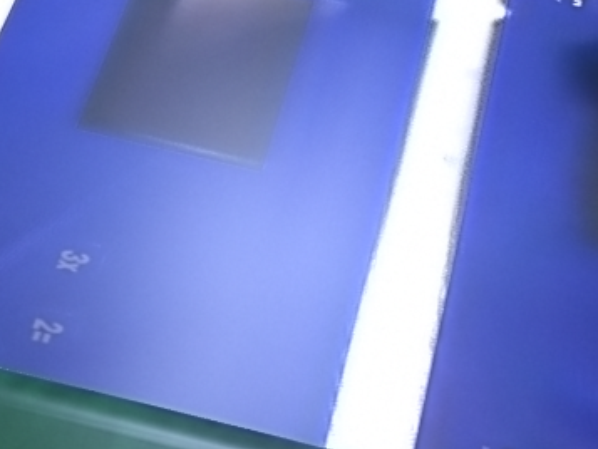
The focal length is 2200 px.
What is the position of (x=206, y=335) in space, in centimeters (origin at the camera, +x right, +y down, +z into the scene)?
(-6.2, 7.5, 148.7)

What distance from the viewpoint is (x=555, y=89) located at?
5.634 ft

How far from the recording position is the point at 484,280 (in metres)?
1.560

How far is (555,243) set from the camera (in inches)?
62.83

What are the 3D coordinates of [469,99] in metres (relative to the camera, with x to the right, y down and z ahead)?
(0.131, -0.096, 1.696)

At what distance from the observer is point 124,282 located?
4.961 ft

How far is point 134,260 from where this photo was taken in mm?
1528

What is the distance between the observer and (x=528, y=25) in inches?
69.62

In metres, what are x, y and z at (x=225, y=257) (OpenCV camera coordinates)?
(-0.052, 0.023, 1.542)

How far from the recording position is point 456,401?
1.476m

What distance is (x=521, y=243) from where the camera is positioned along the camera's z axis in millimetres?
1591

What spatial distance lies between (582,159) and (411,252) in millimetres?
176

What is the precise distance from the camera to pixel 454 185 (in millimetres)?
1626
